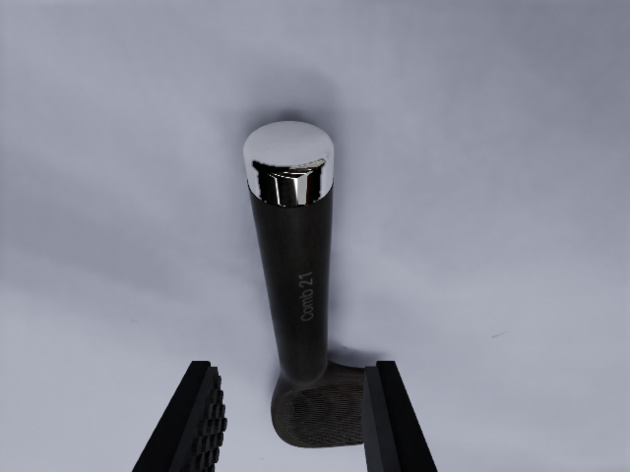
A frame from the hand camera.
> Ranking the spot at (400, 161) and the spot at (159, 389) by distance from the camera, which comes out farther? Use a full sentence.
Depth comparison of the spot at (400, 161) and the spot at (159, 389): the farther is the spot at (159, 389).
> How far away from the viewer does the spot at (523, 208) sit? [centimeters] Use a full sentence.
Seen from the camera, the spot at (523, 208) lies at a depth of 10 cm.
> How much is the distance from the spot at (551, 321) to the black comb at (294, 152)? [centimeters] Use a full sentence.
The black comb at (294, 152) lies at a distance from the spot at (551, 321) of about 13 cm.
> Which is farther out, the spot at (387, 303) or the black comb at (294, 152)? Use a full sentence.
From the camera's viewpoint, the farther of the spot at (387, 303) and the black comb at (294, 152) is the spot at (387, 303).
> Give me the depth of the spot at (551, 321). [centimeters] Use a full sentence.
The range from the camera to the spot at (551, 321) is 14 cm.
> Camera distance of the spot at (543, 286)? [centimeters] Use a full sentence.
The spot at (543, 286) appears at a camera distance of 12 cm.
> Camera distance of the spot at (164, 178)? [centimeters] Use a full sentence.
Looking through the camera, the spot at (164, 178) is about 9 cm away.
